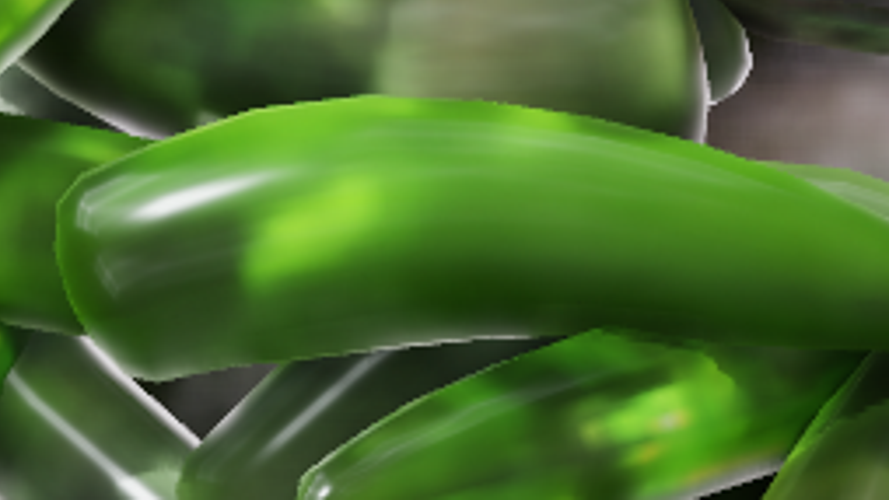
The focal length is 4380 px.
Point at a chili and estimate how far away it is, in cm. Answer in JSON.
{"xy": [733, 232], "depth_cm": 34.7}
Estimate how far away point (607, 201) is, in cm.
34.6
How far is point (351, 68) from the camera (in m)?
0.378
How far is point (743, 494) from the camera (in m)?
0.367
